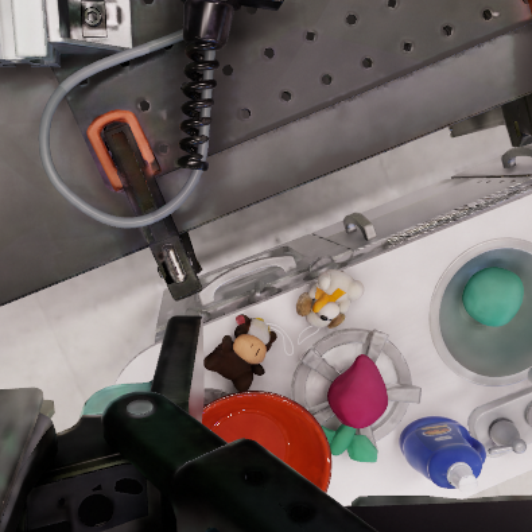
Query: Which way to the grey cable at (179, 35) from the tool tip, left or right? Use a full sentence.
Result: To reach the grey cable at (179, 35), the hand has to go left.
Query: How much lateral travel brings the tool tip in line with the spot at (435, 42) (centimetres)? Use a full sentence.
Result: Lining my fingers up with the spot at (435, 42) takes a sideways move of 7.7 cm to the right.
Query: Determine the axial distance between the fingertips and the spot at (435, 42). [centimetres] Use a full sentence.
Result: Measured along the approach axis, the fingertips are short of the spot at (435, 42) by 27.9 cm.
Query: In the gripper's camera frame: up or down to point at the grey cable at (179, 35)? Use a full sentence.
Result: In the gripper's camera frame, the direction toward the grey cable at (179, 35) is up.
